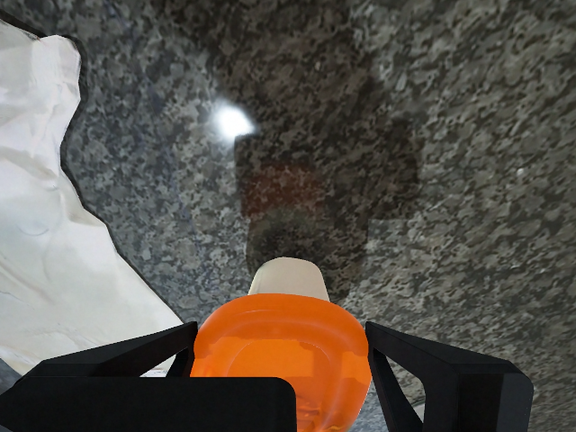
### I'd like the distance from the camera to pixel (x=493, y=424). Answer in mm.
77 millimeters.

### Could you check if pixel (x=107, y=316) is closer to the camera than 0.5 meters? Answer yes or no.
Yes.

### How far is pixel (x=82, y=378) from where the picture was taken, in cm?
7.3 centimeters.

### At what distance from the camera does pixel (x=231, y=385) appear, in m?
0.071 meters.

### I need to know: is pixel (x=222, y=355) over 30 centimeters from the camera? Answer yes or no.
No.

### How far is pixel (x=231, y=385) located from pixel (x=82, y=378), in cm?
3.7 centimeters.

